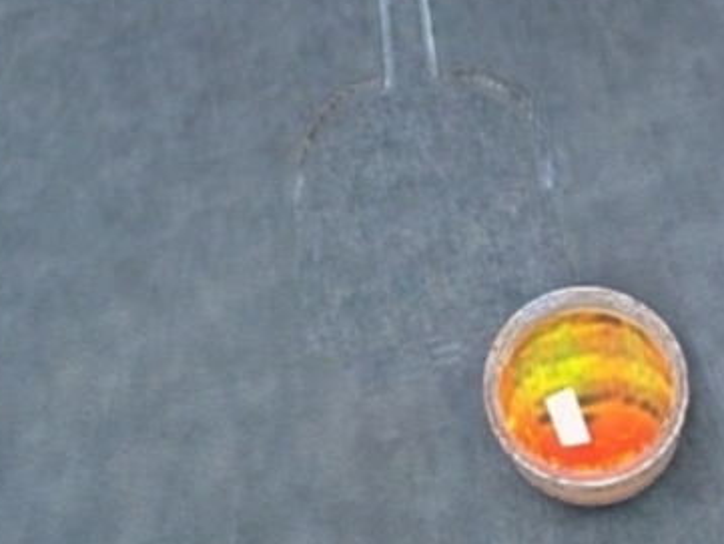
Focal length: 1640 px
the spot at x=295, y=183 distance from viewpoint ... 82.2 cm
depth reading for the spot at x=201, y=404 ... 79.7 cm
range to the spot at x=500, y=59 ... 82.4 cm
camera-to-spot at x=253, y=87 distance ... 84.2 cm
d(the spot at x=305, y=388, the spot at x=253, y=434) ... 3.3 cm
